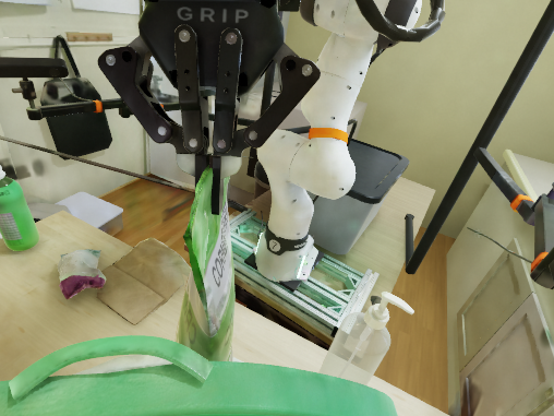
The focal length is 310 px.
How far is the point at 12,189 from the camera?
627 millimetres

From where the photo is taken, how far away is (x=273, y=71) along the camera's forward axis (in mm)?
1074

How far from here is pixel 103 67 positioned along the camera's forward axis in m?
0.173

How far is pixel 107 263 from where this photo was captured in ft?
2.351

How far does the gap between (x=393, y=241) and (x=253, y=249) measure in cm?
58.0

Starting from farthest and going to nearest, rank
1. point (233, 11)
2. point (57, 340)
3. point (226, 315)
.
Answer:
point (57, 340) > point (226, 315) > point (233, 11)

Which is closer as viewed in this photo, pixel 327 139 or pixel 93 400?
pixel 93 400

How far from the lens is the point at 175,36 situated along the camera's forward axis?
0.168 meters

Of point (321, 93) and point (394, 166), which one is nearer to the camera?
point (321, 93)

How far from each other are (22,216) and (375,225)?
115.5 centimetres

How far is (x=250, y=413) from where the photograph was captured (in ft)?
0.396

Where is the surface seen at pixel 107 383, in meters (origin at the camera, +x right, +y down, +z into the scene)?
(-0.063, 0.065, 0.114)

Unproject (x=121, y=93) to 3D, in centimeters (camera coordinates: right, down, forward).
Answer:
(-9.0, -6.6, 17.7)

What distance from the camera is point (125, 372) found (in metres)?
0.118

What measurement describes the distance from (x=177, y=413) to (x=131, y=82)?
0.166m

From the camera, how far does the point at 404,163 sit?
1.190m
